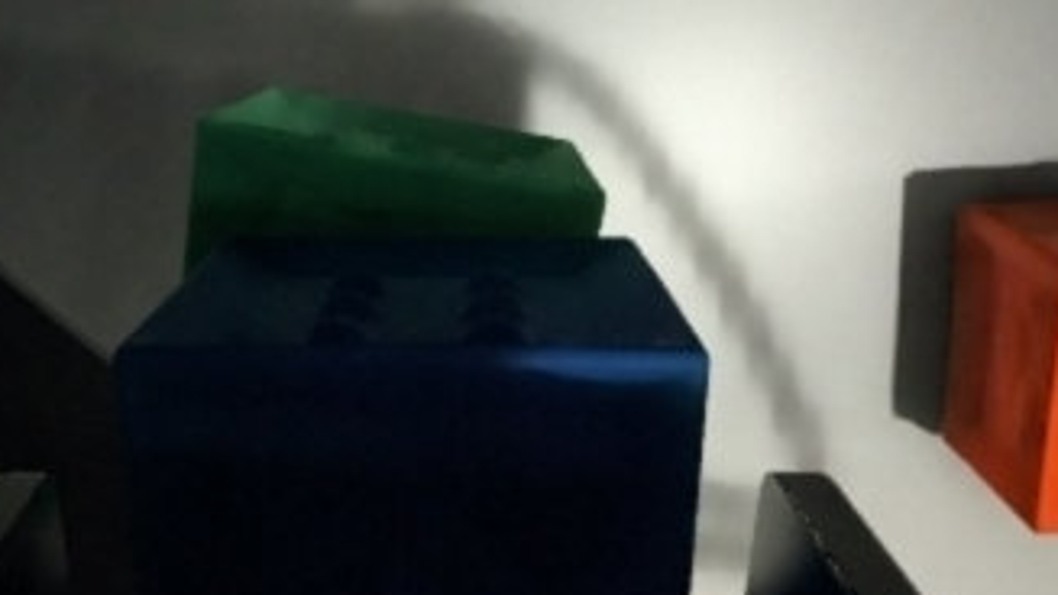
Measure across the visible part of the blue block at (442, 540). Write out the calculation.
Physical span ~ 5.3 cm
Edge pixels: (130, 540), (694, 540)
Span in pixels = 694 - 130 = 564 px
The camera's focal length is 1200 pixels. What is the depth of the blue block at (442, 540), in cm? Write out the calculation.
Depth = focal length * physical span / span in pixels = 1200 * 5.3 / 564 = 11.3 cm
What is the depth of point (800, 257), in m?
0.27
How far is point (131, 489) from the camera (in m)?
0.11
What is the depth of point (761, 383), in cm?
27.8
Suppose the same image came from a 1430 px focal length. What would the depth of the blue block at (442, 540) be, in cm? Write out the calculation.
Depth = focal length * physical span / span in pixels = 1430 * 5.3 / 564 = 13.4 cm
